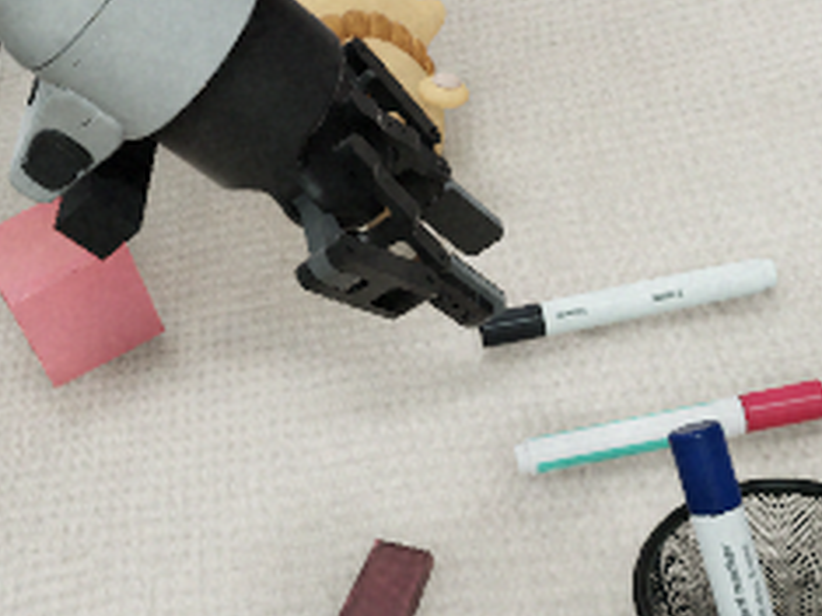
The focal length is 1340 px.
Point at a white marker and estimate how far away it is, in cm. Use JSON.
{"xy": [547, 449], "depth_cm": 60.2}
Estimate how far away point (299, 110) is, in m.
0.50
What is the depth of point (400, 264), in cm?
52.4
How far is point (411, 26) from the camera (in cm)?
77.1
